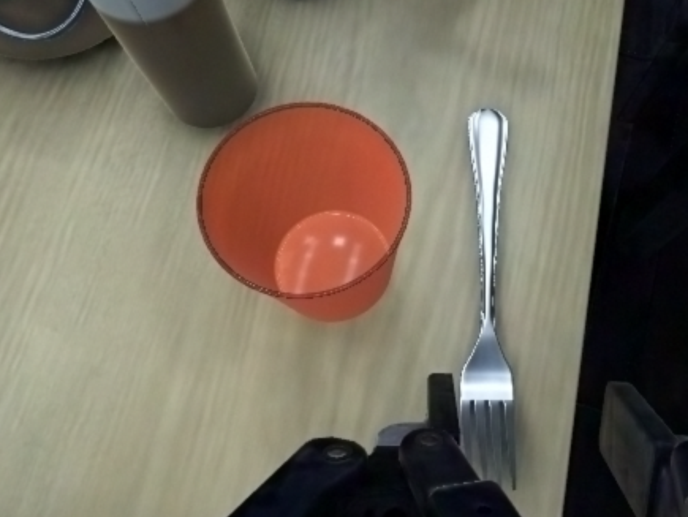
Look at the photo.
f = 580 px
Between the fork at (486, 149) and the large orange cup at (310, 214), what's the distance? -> approx. 9.5 cm
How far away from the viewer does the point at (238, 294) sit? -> approx. 28.6 cm
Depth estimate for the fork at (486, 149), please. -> approx. 29.3 cm
